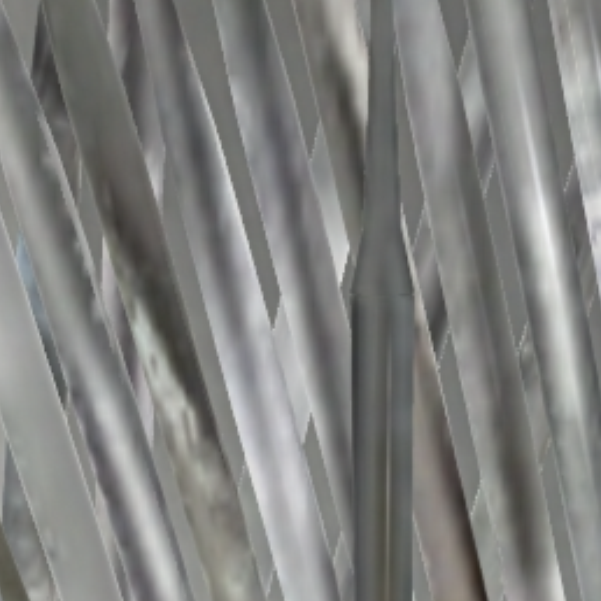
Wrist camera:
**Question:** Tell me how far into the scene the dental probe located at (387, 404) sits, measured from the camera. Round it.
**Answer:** Approximately 9cm

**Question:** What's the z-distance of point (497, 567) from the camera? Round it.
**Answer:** Approximately 10cm

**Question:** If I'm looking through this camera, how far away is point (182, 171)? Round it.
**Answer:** Approximately 9cm

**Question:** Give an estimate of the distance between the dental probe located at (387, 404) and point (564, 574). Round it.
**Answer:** Approximately 3cm

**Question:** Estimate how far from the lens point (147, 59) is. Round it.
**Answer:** Approximately 9cm

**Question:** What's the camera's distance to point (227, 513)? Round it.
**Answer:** Approximately 9cm

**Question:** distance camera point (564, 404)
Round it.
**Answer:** Approximately 9cm

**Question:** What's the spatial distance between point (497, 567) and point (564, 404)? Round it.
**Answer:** Approximately 2cm

